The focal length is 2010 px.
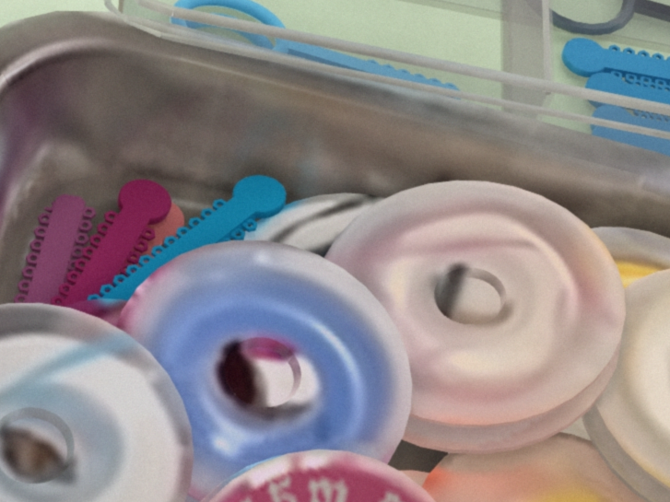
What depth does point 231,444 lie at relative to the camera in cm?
35.2

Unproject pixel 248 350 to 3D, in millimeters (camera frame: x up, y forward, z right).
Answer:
(-18, 364, -16)

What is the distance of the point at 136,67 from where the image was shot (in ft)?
1.340

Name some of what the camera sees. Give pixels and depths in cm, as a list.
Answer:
- blue ligature stick (579, 60): 47.0 cm

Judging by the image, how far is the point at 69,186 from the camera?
415mm

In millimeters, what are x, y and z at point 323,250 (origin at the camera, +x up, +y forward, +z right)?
(0, 407, -2)

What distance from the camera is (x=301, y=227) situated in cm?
41.1

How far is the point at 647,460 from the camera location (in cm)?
37.8

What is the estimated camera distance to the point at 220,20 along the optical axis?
1.341 ft

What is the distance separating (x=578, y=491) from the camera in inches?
14.97

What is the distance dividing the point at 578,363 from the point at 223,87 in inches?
3.70

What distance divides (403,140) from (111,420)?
0.108 metres

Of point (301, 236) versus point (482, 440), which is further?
point (301, 236)

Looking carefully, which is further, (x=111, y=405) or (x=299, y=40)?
(x=299, y=40)

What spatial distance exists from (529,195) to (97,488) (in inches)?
4.60

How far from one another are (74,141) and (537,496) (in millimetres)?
119

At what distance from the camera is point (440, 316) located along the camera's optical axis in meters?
0.385

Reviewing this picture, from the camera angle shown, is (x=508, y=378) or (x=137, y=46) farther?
(x=137, y=46)
